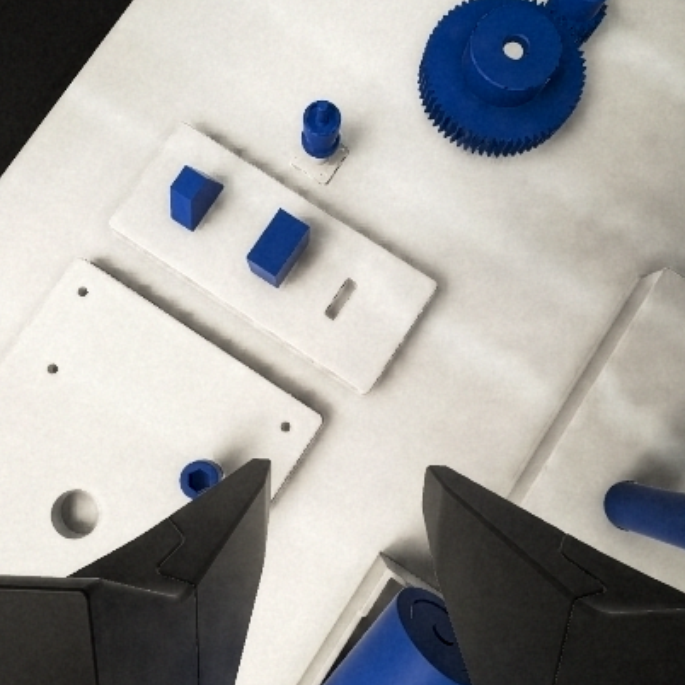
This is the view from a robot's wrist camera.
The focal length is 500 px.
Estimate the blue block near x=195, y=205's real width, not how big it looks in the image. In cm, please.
1.6 centimetres
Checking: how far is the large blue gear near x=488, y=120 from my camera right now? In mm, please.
191 millimetres
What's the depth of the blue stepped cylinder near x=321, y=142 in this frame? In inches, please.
7.0 inches
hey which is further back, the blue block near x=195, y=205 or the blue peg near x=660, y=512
the blue block
